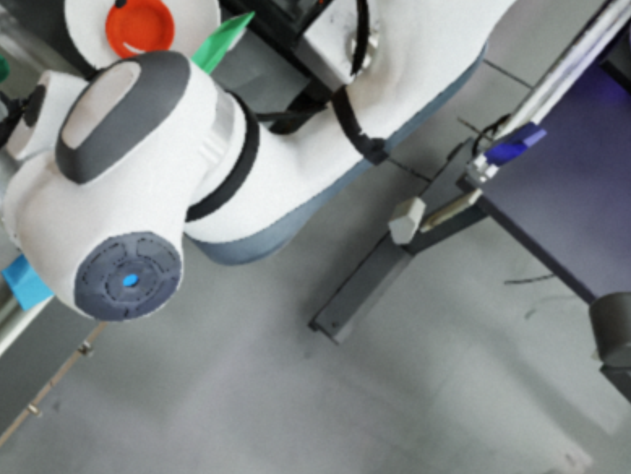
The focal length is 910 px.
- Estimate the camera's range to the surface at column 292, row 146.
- ~0.66 m
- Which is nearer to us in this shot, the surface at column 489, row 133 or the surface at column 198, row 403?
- the surface at column 198, row 403
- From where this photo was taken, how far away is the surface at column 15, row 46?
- ~1.06 m
